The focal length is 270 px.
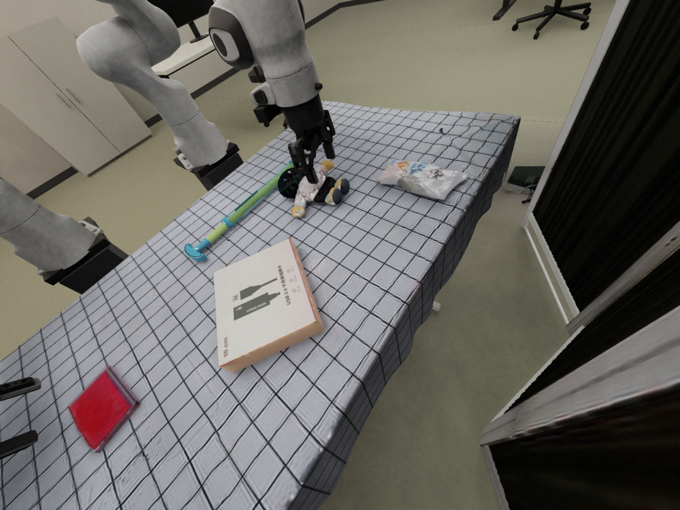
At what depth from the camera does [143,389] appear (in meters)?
0.470

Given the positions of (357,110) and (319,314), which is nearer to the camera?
(319,314)

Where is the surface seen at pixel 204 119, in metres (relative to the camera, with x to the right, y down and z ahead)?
(-0.439, -0.437, 0.862)

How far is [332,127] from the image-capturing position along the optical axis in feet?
1.940

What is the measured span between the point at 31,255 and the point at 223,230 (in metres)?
0.517

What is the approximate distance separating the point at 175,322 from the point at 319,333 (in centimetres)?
31.6

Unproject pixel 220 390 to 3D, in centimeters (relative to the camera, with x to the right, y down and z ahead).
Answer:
(-19.5, 22.0, 43.5)

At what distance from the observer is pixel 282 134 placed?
3.124 ft

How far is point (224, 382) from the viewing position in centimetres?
44.2

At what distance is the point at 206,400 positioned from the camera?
430 millimetres

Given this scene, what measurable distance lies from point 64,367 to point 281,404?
495 mm

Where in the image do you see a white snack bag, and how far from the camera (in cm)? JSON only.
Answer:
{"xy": [417, 174], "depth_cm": 59.6}

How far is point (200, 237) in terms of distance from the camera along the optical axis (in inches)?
27.52

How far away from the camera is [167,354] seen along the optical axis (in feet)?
1.648

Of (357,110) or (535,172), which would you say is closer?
(357,110)

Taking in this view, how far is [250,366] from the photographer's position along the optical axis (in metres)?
0.448

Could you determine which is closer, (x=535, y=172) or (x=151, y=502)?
(x=151, y=502)

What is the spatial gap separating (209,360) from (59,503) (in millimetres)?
262
